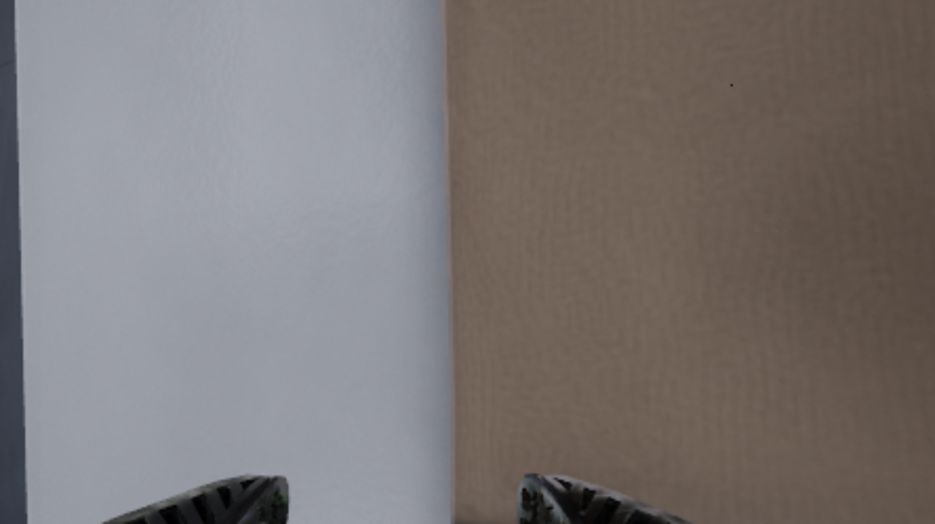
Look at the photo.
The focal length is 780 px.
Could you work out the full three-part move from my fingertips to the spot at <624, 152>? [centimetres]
right by 4, up by 3, forward by 5
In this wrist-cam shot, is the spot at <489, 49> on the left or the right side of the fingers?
right
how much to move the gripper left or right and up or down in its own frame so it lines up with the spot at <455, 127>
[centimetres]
right by 1, up by 4
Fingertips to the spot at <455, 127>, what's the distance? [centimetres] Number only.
8
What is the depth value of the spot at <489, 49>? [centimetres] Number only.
15
